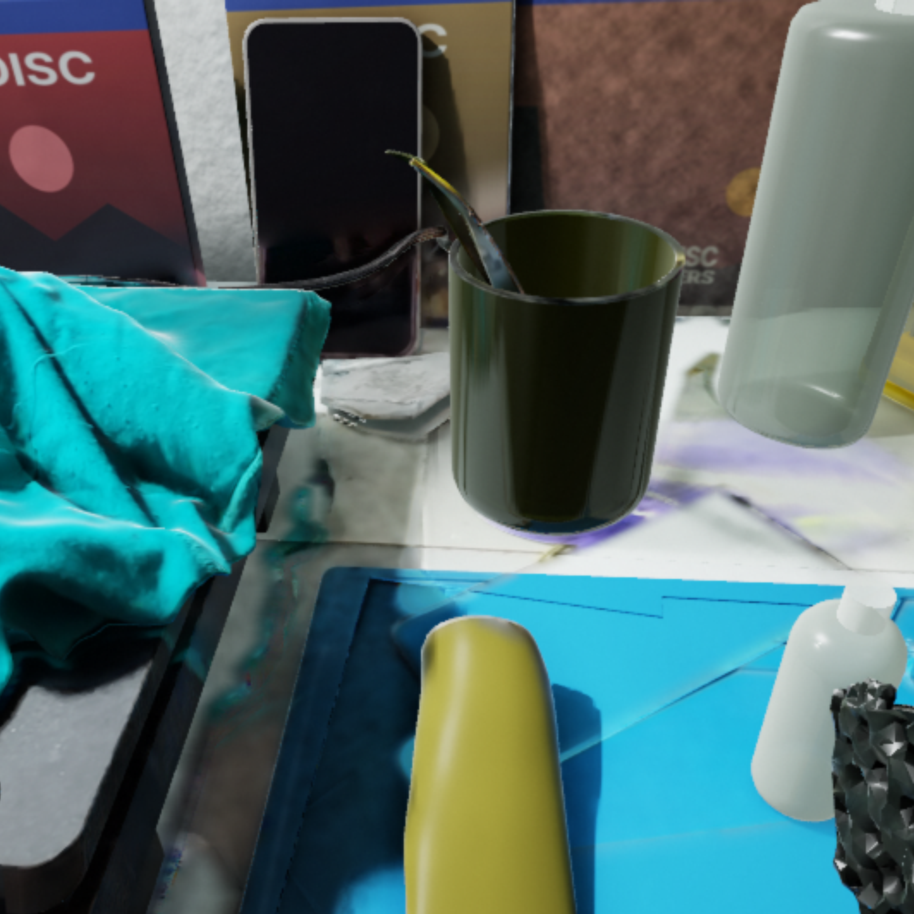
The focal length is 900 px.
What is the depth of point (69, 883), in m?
0.180
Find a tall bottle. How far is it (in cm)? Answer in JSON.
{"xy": [868, 97], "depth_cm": 30.5}
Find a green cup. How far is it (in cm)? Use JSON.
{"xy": [574, 334], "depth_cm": 29.3}
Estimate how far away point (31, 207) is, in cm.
46.1
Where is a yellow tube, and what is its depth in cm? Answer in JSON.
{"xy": [499, 897], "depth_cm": 22.1}
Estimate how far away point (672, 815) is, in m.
0.254
